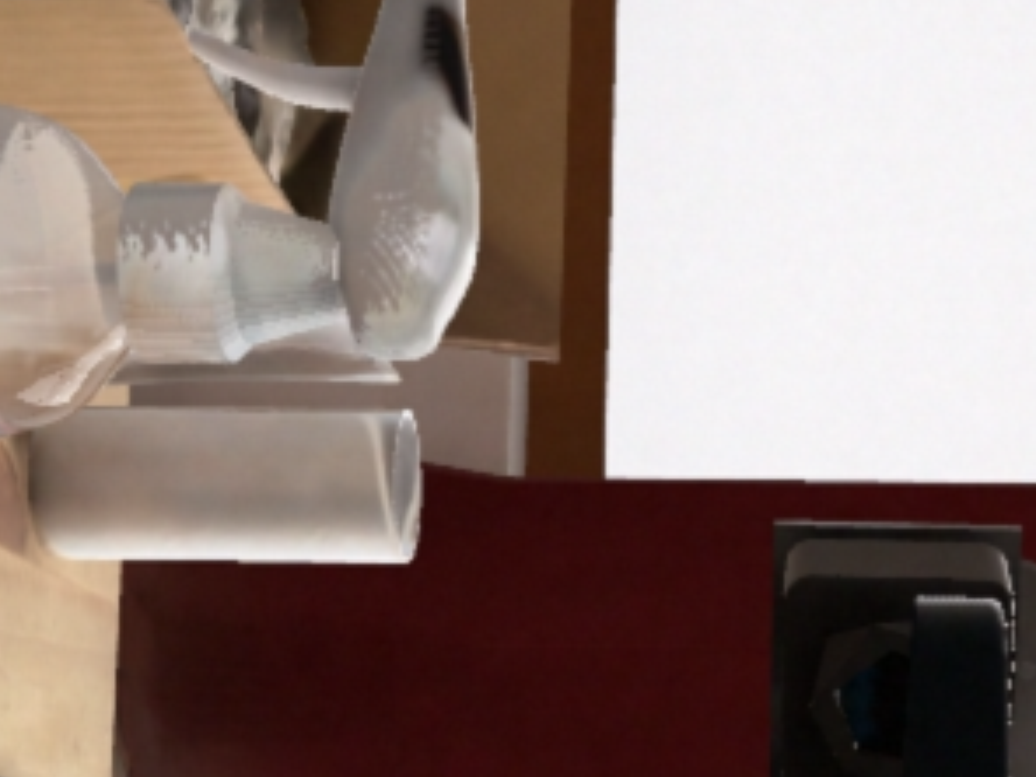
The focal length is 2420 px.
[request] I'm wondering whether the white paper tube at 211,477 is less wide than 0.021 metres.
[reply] no
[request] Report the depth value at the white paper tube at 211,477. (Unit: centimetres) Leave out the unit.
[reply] 71
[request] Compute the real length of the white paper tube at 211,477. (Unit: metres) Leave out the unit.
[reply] 0.12
